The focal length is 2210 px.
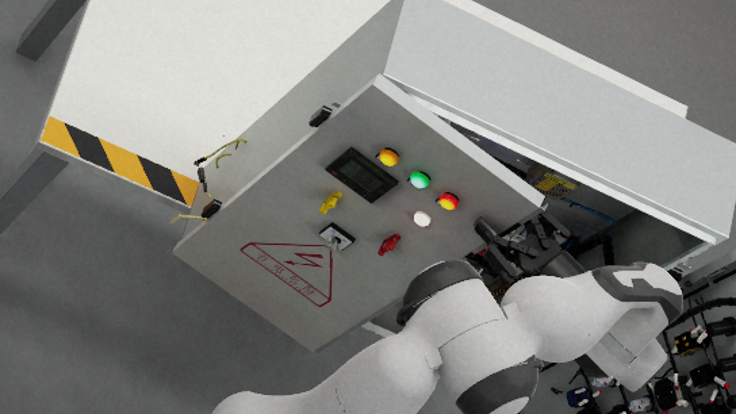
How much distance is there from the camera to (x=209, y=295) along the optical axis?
4770 millimetres

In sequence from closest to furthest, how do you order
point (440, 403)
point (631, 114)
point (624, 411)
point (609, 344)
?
1. point (609, 344)
2. point (631, 114)
3. point (624, 411)
4. point (440, 403)

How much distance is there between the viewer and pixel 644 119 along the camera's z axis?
3.328 m

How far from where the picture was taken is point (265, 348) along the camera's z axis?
4.789 meters

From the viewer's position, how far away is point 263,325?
4.804 meters

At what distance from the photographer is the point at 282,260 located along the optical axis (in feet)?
12.000

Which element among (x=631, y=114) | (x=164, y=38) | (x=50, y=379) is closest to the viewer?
(x=631, y=114)

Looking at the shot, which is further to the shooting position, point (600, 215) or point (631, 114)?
point (600, 215)

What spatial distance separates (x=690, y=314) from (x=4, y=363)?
164.9 centimetres

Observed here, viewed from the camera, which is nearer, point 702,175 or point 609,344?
point 609,344

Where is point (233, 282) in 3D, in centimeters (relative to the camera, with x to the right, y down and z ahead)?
(-23.1, 12.9, 379.5)

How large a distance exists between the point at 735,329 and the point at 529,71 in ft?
1.734

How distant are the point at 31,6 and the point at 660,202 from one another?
196.0 cm

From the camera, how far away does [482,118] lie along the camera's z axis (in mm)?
3199

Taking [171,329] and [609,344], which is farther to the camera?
[171,329]

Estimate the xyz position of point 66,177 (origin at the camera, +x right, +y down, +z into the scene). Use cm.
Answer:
(-64.1, -6.2, 471.2)

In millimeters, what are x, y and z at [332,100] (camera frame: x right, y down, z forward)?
(-54, -160, 3332)

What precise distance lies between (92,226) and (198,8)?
850mm

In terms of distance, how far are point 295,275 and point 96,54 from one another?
0.561 metres

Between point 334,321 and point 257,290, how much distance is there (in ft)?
0.480

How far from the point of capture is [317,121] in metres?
3.293

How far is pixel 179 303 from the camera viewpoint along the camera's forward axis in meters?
4.733

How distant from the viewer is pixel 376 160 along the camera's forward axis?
3.287 meters
